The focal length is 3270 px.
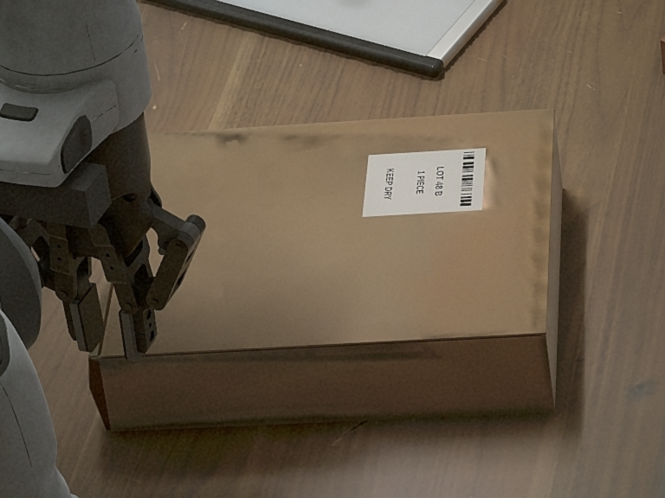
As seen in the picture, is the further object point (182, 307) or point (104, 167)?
point (182, 307)

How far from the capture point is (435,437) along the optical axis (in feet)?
6.470

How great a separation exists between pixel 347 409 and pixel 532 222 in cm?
16.2

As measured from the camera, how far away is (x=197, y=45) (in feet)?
7.556

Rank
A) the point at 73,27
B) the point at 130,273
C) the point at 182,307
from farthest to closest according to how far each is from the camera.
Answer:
1. the point at 182,307
2. the point at 130,273
3. the point at 73,27

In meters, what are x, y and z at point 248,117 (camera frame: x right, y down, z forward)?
(-0.057, -0.090, 2.233)

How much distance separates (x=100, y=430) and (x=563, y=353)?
289 mm

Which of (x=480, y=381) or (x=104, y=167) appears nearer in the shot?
(x=104, y=167)

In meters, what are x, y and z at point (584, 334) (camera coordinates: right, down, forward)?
(0.156, 0.053, 2.024)

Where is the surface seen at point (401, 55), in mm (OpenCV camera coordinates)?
(47, -133, 2245)

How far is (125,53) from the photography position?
69.93 inches

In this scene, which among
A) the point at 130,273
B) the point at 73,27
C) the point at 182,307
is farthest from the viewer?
the point at 182,307

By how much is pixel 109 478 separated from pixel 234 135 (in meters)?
0.261

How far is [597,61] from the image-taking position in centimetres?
222.9

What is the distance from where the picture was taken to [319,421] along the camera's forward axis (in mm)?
1994

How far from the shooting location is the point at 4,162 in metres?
1.748

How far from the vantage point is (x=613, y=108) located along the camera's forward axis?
2.189 metres

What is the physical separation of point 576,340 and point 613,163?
0.560ft

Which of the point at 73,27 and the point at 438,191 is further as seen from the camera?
the point at 438,191

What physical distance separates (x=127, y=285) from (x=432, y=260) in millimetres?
215

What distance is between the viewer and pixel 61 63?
1.758 meters

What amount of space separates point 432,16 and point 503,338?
40.6 centimetres

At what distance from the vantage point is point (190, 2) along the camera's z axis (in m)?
2.326
